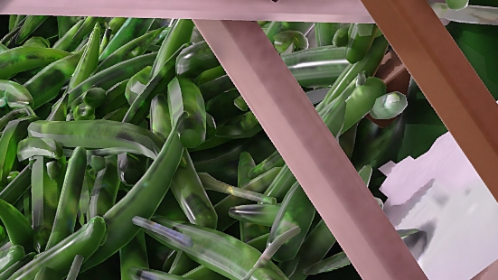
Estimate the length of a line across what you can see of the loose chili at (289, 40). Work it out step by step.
True size ≈ 2.4 cm
Edge pixels: (274, 44), (306, 37)
Apparent size = sqrt((306 - 274)^2 + (44 - 37)^2) = 33 px
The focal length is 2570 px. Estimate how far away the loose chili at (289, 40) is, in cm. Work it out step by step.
Depth = focal length * true size / apparent size = 2570 * 2.4 / 33 = 186.9 cm
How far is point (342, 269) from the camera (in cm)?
164.5
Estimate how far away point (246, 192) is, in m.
1.721
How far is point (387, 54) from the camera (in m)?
1.729
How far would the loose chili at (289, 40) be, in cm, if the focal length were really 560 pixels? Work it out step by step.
Depth = focal length * true size / apparent size = 560 * 2.4 / 33 = 40.7 cm
